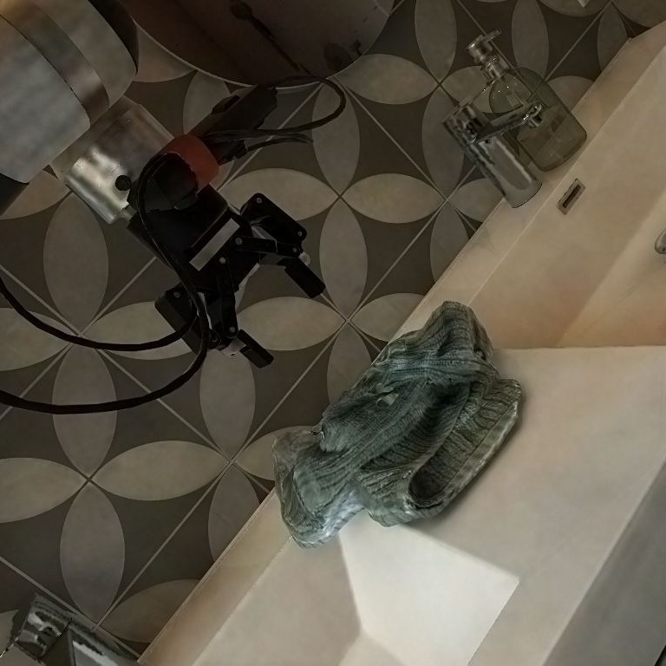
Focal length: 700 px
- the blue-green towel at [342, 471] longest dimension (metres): 0.244
